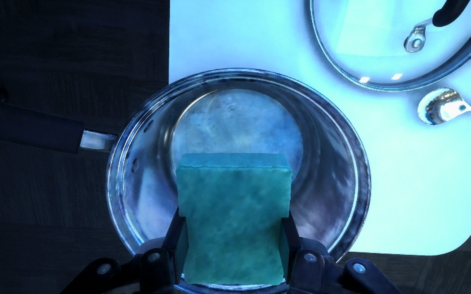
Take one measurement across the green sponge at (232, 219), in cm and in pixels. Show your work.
Real size ≈ 5.2 cm
Edges: (186, 219), (280, 219)
Size in the image = 280 - 186 = 94 px
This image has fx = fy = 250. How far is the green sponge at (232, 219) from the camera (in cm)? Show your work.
Distance from the camera = focal length * real size / size in the image = 250 * 5.2 / 94 = 13.8 cm
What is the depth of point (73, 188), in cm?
97.2
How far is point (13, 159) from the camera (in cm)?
93.4
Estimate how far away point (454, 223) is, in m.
0.293
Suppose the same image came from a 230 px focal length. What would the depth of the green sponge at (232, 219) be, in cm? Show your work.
Distance from the camera = focal length * real size / size in the image = 230 * 5.2 / 94 = 12.7 cm
